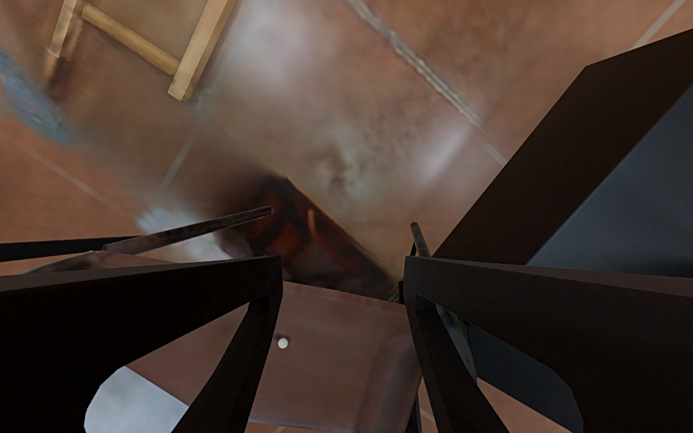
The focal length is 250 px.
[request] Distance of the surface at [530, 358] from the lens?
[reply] It's 15.0 inches away.
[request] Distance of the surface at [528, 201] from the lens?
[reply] It's 15.7 inches away.
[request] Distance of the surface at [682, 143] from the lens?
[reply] It's 11.8 inches away.
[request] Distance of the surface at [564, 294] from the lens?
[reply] It's 1.0 inches away.
